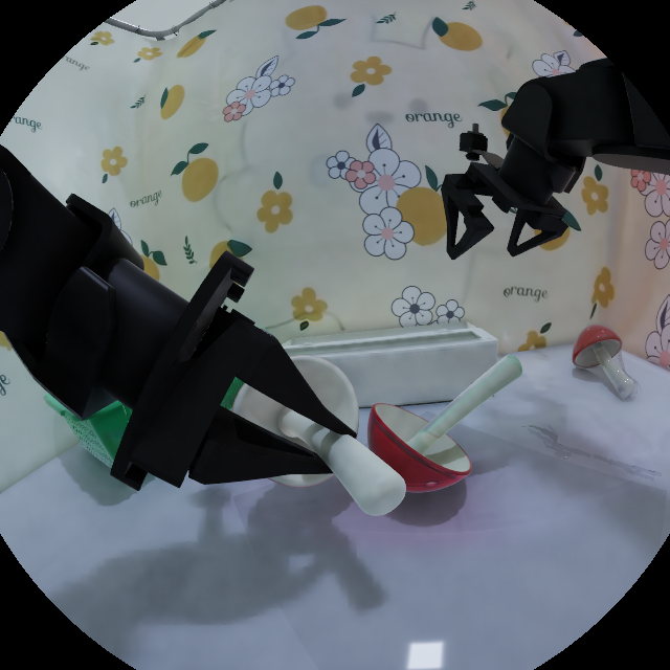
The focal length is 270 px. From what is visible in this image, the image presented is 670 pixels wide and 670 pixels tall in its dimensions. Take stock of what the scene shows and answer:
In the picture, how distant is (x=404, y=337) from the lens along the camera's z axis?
39.3cm

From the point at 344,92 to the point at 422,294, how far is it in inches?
15.28

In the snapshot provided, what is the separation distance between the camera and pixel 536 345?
0.439m

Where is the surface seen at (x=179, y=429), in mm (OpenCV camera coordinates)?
(-55, 34, 80)

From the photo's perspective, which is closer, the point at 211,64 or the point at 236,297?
the point at 236,297

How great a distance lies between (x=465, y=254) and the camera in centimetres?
39.7

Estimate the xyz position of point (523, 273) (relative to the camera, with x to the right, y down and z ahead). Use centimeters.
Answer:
(33.7, -10.9, 38.8)

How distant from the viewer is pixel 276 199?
421 millimetres

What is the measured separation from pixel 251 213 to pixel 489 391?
1.512ft

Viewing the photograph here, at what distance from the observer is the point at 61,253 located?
0.064 metres

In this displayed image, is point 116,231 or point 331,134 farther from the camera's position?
point 331,134

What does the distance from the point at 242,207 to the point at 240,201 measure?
14 mm

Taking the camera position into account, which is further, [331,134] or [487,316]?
[487,316]

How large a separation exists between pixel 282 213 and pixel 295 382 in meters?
0.407

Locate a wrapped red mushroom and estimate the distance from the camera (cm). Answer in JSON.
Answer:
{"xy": [605, 361], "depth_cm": 23.4}

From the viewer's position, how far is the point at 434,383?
33.0cm

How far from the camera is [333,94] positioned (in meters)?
0.331

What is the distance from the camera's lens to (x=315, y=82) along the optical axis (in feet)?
1.065
